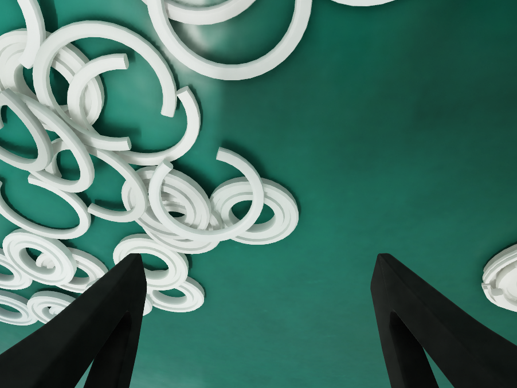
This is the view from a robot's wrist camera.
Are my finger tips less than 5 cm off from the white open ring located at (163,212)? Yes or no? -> no
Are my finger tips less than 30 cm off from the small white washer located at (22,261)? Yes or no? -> yes
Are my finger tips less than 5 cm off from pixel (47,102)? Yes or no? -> no
